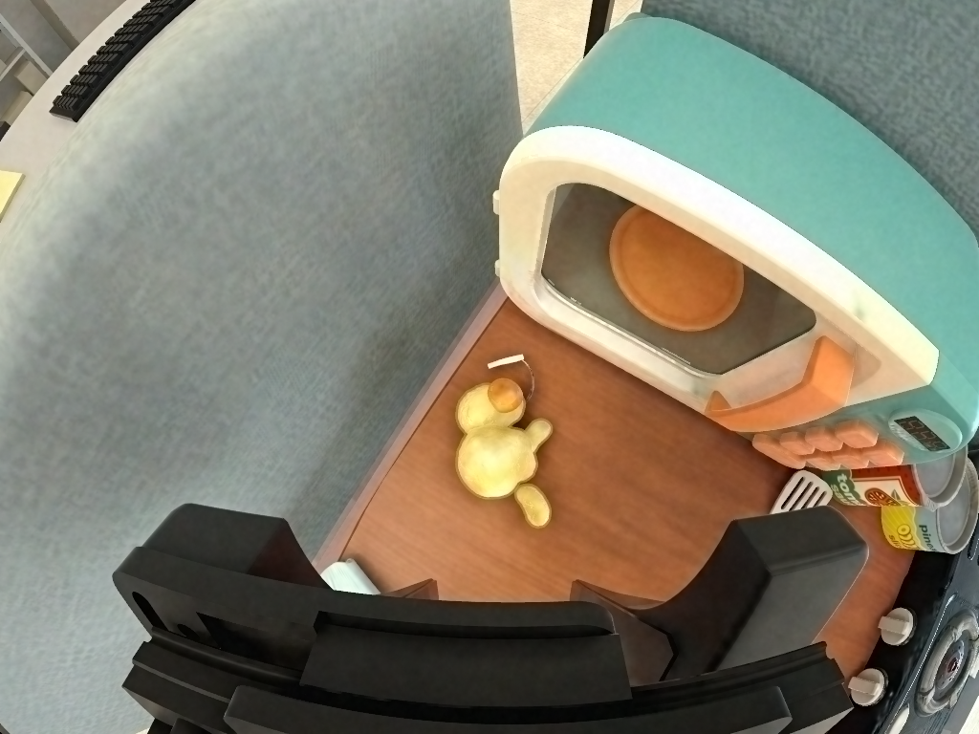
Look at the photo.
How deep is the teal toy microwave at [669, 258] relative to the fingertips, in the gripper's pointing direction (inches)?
about 1.6 in
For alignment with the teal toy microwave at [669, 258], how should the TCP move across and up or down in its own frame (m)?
right: 0.056 m, up: 0.114 m
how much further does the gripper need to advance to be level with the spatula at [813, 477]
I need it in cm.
about 6.6 cm
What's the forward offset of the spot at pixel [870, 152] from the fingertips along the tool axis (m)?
about 0.024 m
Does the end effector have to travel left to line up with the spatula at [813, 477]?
no
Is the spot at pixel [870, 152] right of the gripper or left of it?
right
